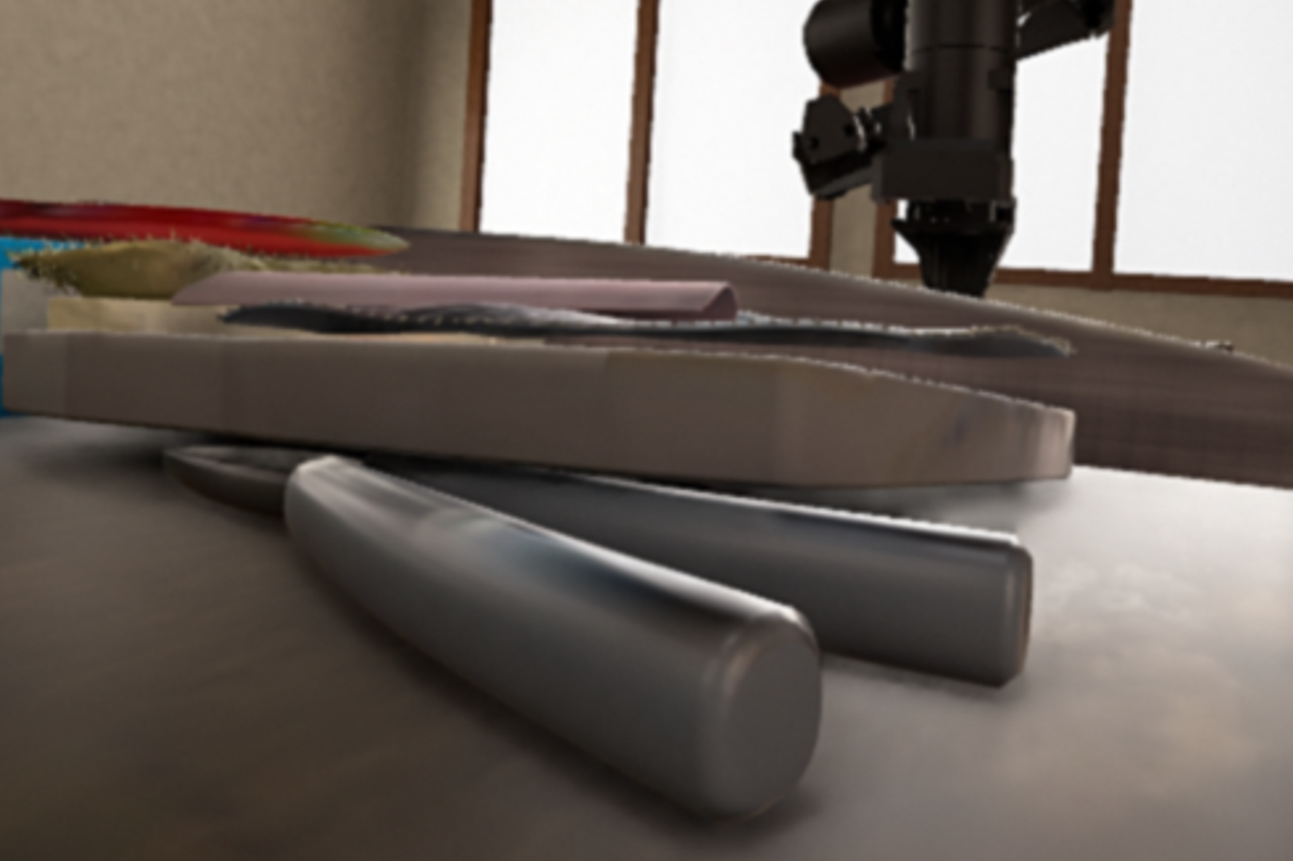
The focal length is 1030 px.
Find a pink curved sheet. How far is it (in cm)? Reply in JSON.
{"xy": [425, 290], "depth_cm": 18.8}
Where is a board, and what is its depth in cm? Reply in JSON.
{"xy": [759, 425], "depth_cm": 12.7}
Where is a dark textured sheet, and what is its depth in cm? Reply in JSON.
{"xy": [799, 333], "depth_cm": 15.2}
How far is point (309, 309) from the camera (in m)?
0.18
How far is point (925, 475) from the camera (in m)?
0.16
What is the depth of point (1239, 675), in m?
0.12
